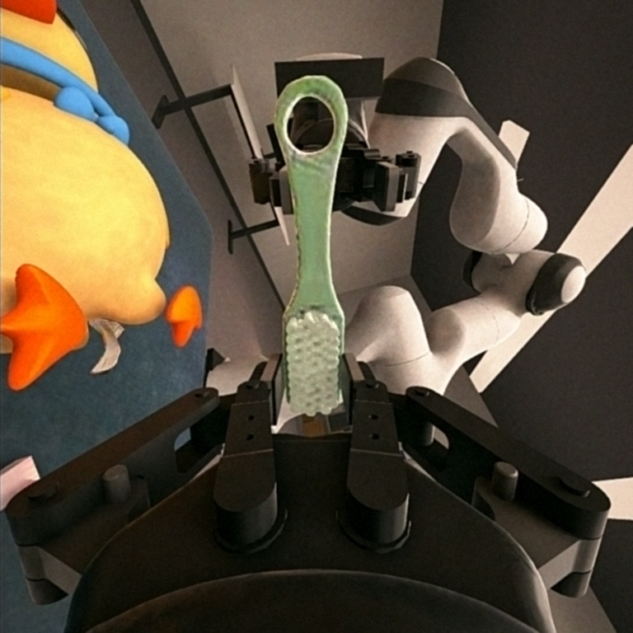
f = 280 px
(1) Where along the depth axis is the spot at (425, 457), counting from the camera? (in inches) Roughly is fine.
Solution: Around 4 inches
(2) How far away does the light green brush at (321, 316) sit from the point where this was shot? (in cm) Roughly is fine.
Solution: Around 14 centimeters
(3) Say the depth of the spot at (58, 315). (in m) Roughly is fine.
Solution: Around 0.10 meters
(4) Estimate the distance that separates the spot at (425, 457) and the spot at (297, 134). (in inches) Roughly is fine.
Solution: Around 12 inches
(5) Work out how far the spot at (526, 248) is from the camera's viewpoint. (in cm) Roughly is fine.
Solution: Around 51 centimeters
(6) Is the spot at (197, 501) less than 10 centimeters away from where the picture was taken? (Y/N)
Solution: Y
